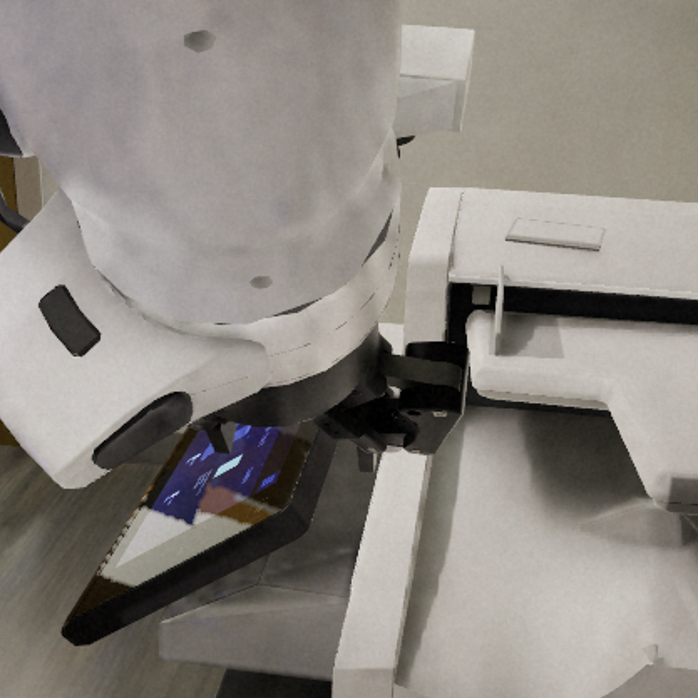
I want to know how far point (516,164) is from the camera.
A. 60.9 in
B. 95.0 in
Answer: B.
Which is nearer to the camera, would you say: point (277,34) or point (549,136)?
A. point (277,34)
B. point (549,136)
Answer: A.
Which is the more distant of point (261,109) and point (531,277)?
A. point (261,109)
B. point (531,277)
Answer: B.
